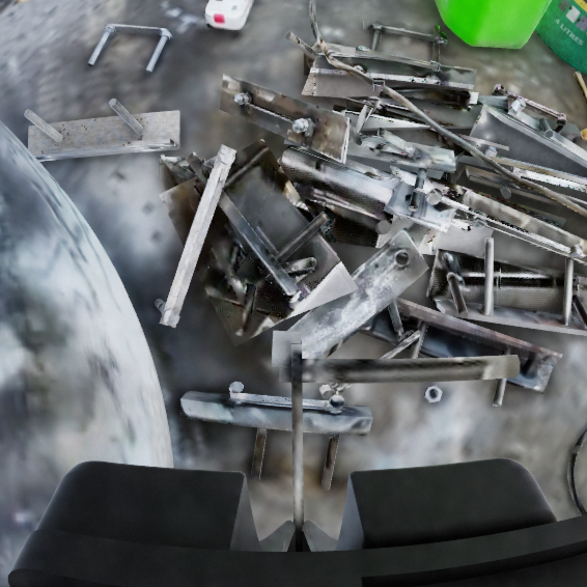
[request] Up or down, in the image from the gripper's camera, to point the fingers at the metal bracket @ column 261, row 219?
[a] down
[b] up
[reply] b
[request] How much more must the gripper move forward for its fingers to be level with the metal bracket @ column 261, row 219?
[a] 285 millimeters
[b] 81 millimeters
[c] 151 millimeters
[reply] a
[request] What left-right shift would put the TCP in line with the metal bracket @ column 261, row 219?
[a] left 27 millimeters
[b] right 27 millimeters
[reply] a
